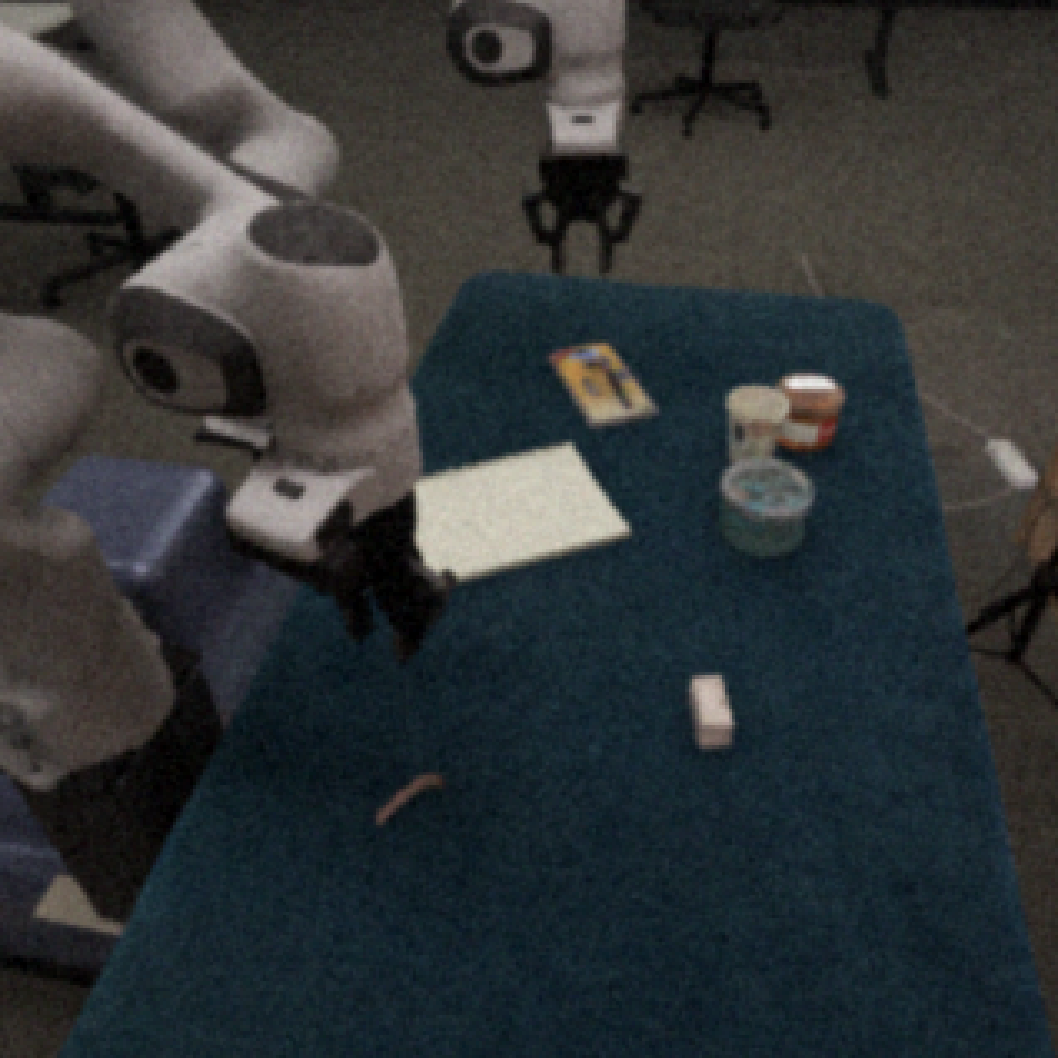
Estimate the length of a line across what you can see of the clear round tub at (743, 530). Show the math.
Physical span ≈ 9.0 cm
Edge pixels: (719, 526), (800, 536)
Apparent span = √((800 − 719)² + (536 − 526)²) = 82 px
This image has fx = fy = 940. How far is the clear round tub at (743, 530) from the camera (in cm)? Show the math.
Depth = focal length × physical span / apparent span = 940 × 9.0 / 82 = 103.2 cm
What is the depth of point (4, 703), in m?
0.840
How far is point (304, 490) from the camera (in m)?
0.564
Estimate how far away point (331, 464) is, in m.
0.564
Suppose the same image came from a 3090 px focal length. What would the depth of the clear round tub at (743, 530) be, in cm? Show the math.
Depth = focal length × physical span / apparent span = 3090 × 9.0 / 82 = 339.1 cm
